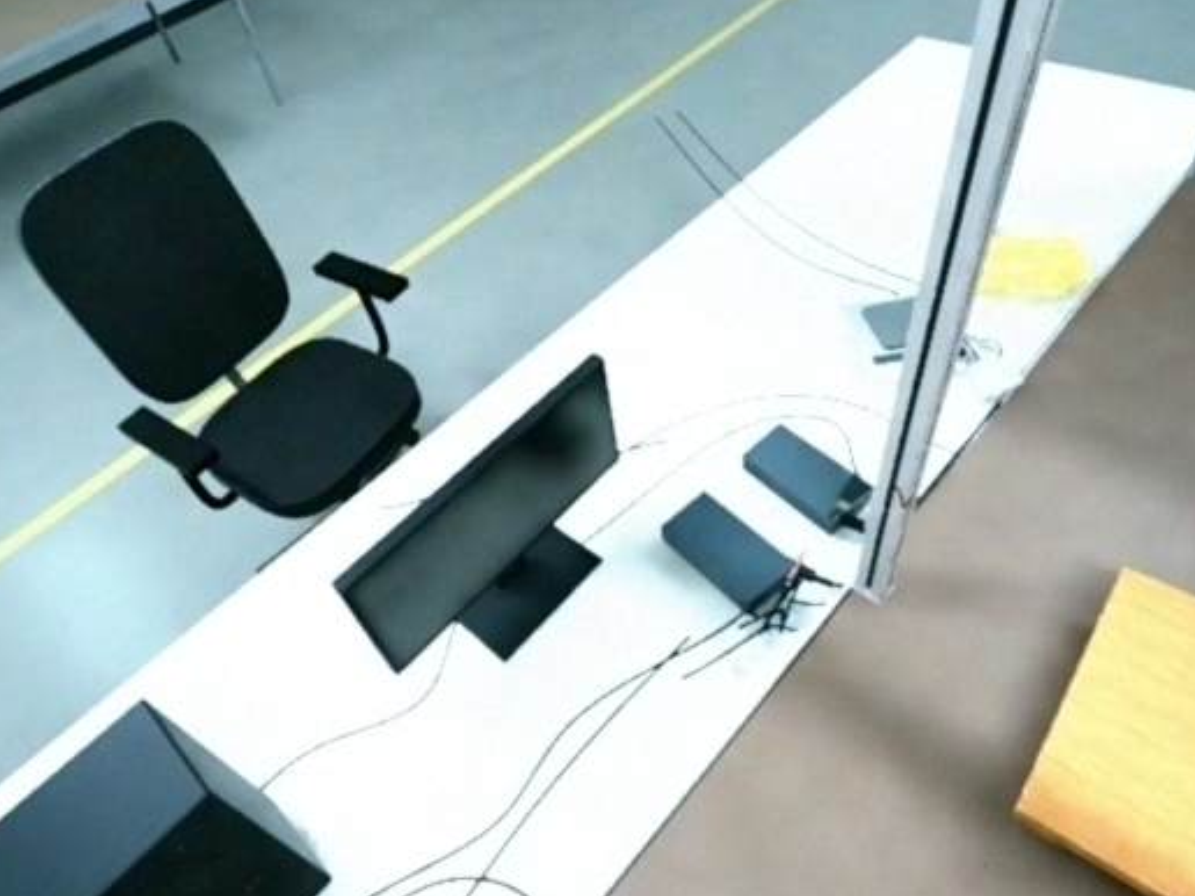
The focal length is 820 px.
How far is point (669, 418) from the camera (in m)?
1.44
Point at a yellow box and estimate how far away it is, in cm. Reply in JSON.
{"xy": [1080, 275], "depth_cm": 147.0}
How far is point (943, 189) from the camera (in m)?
0.69
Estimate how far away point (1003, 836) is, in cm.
93.2
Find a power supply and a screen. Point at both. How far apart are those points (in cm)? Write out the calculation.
Power supply: pixel (794, 479), depth ≈ 125.9 cm
Screen: pixel (500, 516), depth ≈ 110.7 cm
Offset across the image ≈ 44.9 cm
Depth offset = 125.9 − 110.7 = 15.2 cm
Total distance = √(offset across the image² + depth offset²) = √(44.9² + 15.2²) = 47.4 cm
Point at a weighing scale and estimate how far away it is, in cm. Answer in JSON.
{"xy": [862, 333], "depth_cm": 145.1}
